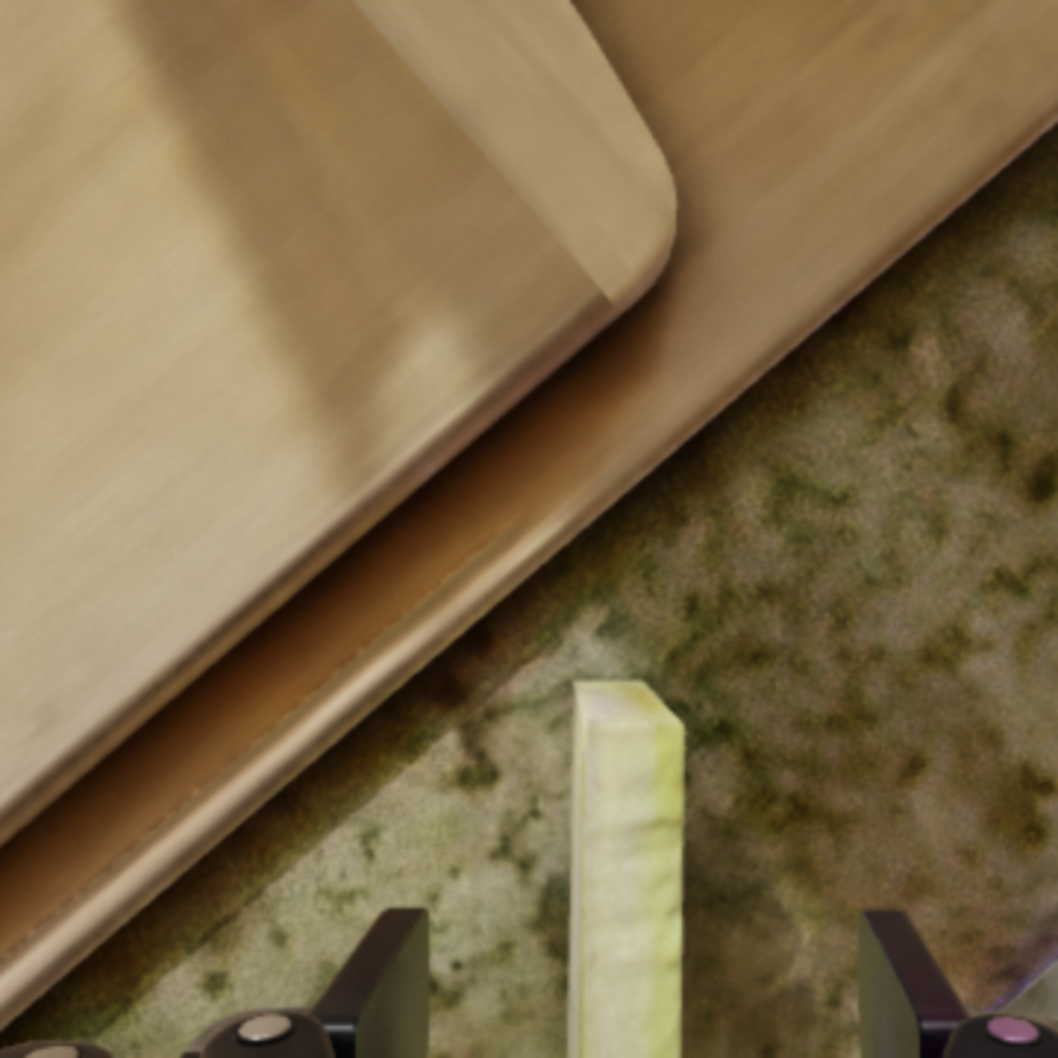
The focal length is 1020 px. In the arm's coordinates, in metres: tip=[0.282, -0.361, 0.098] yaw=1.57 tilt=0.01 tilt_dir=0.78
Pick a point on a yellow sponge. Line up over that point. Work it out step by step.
Yellow sponge: at (615, 836)
Going straight down, the gripper lands at: (646, 885)
Error right in the picture ~ -0.005 m
Error up in the picture ~ 0.010 m
Picture right, in the arm's axes = (cos(yaw), sin(yaw)) = (cos(1.57), sin(1.57)) = (0.001, 1.000)
Picture up, in the arm's axes = (-sin(yaw), cos(yaw)) = (-1.000, 0.001)
Move = error right * picture right + error up * picture up = -0.005 * (0.001, 1.000) + 0.010 * (-1.000, 0.001) = (-0.010, -0.005) m
New position = tip + move = (0.282, -0.361) + (-0.010, -0.005) = (0.272, -0.366) m
Distance to move = sqrt((-0.010)**2 + (-0.005)**2) = 0.011 m
Lined up to begin with (within 0.02 m)? 0.011 < 0.02, so yes
